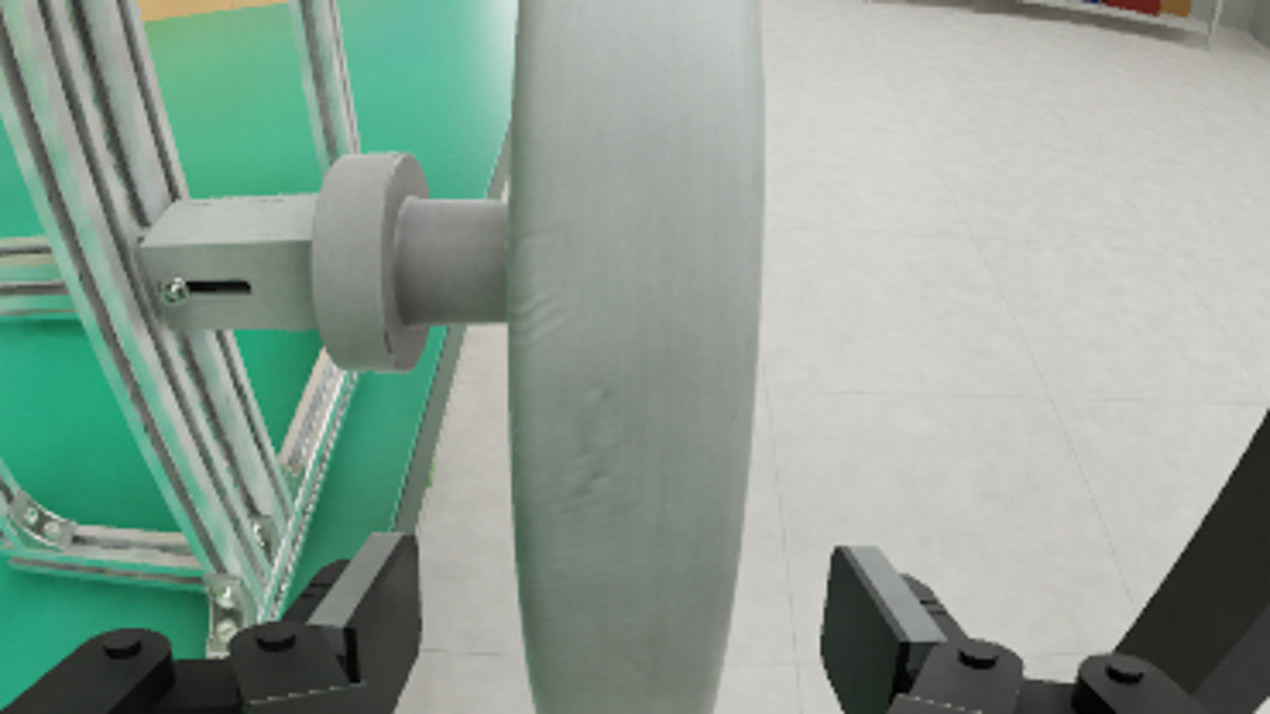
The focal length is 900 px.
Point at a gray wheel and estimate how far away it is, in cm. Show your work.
Position in the image: (616, 200)
Edges: (508, 247), (765, 247)
Span in pixels = 765 − 508 = 257 px
True span ≈ 3.5 cm
Depth = focal length × true span ÷ span in pixels = 900 × 3.5 ÷ 257 = 12.3 cm
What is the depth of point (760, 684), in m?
1.237
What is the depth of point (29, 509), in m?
0.378
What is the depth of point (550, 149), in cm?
11.9
